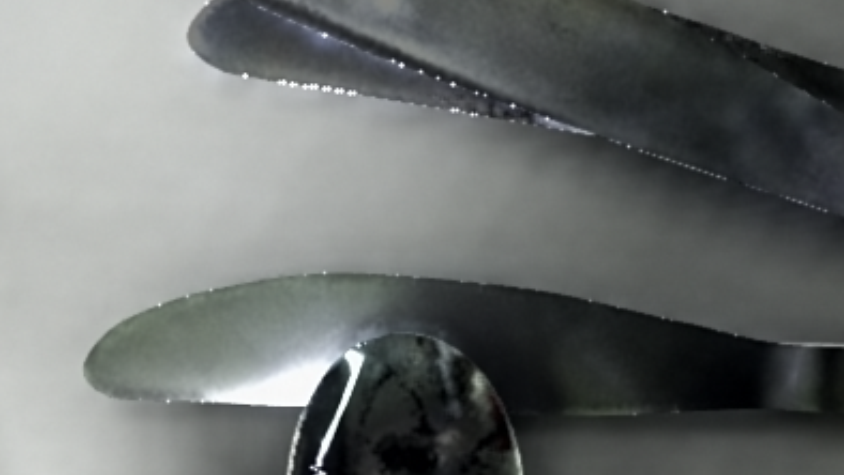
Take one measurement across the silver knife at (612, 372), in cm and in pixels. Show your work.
True size ~ 1.5 cm
Edges: (611, 414), (616, 306)
Size in pixels = sqrt((616 - 611)**2 + (414 - 306)**2) = 108 px
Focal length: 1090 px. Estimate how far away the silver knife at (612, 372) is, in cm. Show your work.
Distance from the camera = focal length * true size / size in pixels = 1090 * 1.5 / 108 = 15.1 cm
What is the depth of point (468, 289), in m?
0.147
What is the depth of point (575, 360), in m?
0.149
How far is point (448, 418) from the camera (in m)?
0.143
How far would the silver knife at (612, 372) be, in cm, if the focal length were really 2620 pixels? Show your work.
Distance from the camera = focal length * true size / size in pixels = 2620 * 1.5 / 108 = 36.4 cm
